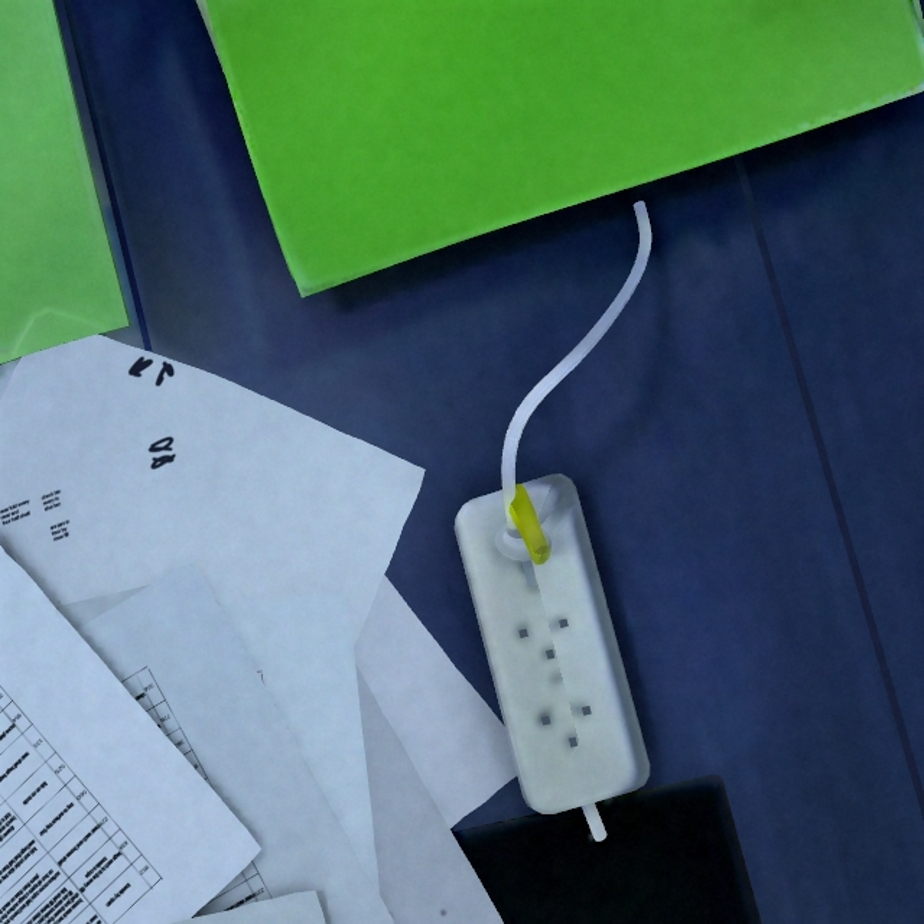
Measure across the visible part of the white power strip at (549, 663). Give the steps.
True size ≈ 5.9 cm
Endpoints: (492, 679), (617, 646)
Apparent size = sqrt((617 - 492)^2 + (679 - 646)^2) = 129 px
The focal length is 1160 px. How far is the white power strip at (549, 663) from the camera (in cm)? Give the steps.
Depth = focal length * true size / apparent size = 1160 * 5.9 / 129 = 53.1 cm
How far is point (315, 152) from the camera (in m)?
0.54
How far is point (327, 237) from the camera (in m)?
0.54
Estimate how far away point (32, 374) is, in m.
0.58
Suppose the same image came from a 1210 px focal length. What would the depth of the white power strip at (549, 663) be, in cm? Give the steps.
Depth = focal length * true size / apparent size = 1210 * 5.9 / 129 = 55.3 cm
